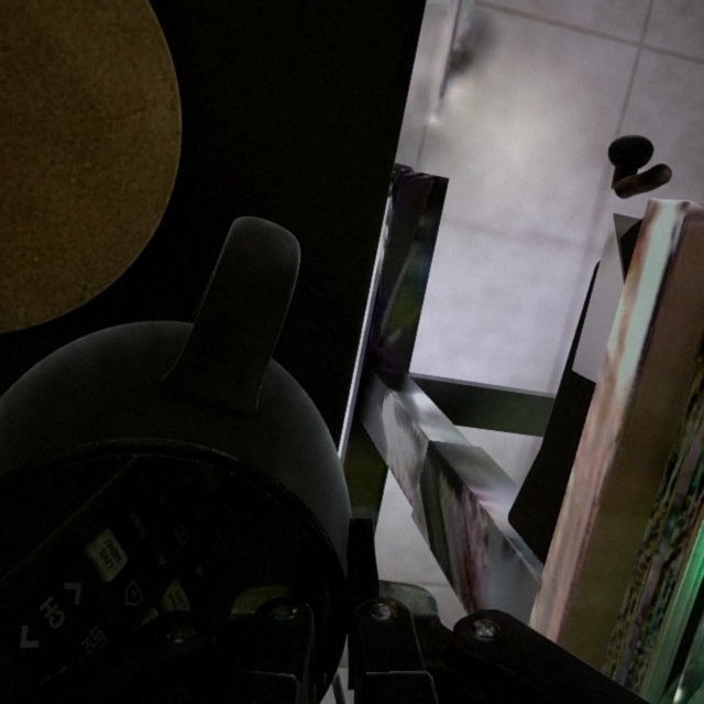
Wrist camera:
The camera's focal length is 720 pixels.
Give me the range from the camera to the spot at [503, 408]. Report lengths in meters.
Estimated at 1.079 m.
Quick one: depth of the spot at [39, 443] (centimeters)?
I'd estimate 14.2 cm.
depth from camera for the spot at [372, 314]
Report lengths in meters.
About 1.001 m from the camera.
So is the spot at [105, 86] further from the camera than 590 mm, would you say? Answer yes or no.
No
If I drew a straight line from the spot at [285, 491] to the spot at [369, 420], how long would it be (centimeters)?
My estimate is 83.7 cm.
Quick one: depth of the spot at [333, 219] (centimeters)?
Roughly 33.4 cm.
